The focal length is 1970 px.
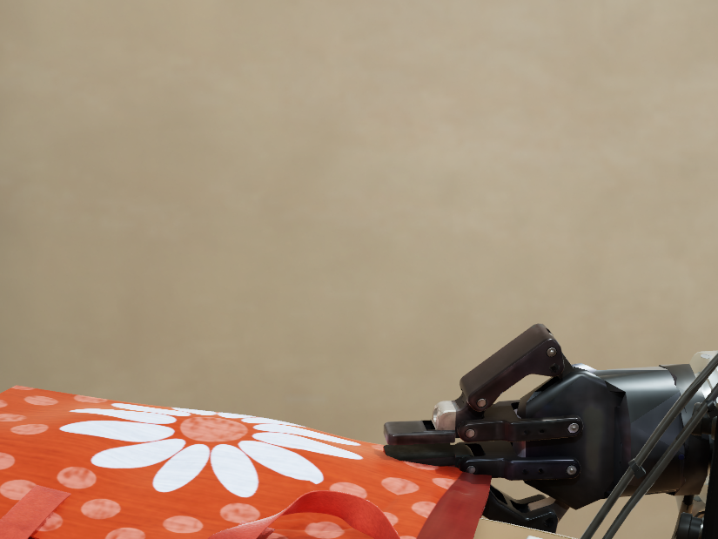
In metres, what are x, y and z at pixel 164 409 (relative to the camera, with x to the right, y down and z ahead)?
(-0.113, 0.081, 1.136)

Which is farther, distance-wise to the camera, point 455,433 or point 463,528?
point 455,433

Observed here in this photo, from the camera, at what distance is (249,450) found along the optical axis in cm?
106.8

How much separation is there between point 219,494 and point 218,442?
0.061 metres

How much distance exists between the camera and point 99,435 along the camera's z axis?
3.505ft

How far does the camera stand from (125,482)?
102.6cm

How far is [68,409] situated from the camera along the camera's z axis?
44.05 inches

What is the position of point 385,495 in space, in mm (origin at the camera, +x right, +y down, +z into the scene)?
(14, 119, 1037)

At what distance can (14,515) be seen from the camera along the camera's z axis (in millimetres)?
978

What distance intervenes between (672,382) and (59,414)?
343mm

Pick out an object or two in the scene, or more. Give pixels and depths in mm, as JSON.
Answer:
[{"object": "red bag", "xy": [168, 514], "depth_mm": 997}]

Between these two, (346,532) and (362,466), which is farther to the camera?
(362,466)

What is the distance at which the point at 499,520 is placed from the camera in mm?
1107

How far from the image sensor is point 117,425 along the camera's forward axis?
108.4cm

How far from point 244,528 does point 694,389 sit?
0.233 metres

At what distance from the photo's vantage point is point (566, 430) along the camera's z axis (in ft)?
3.582

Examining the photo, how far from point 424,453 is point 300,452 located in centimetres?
7.5
